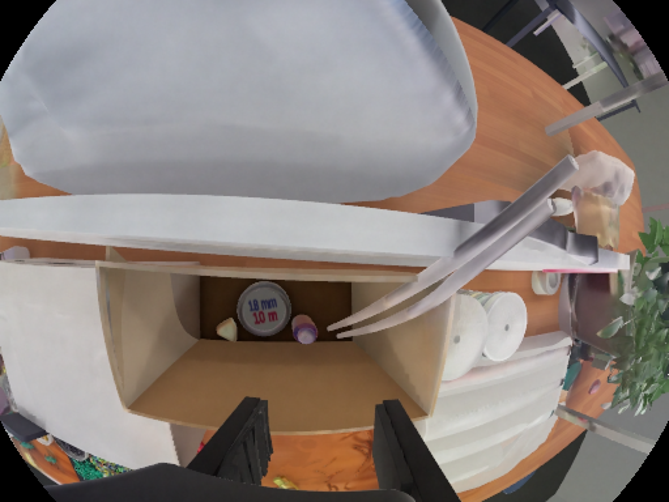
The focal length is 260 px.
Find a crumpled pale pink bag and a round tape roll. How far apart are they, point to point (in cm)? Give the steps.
Crumpled pale pink bag: at (591, 175), depth: about 26.0 cm
Round tape roll: at (254, 309), depth: about 27.1 cm
Difference in the image plane: about 54.3 cm
Depth difference = 27.1 - 26.0 = 1.1 cm
Straight-line distance = sqrt(difference in the image plane^2 + depth difference^2) = sqrt(54.3^2 + 1.1^2) = 54.3 cm
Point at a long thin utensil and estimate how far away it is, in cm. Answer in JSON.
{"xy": [396, 296], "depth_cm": 13.8}
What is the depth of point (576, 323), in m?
0.348
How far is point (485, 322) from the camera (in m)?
0.170
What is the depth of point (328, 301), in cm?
30.7
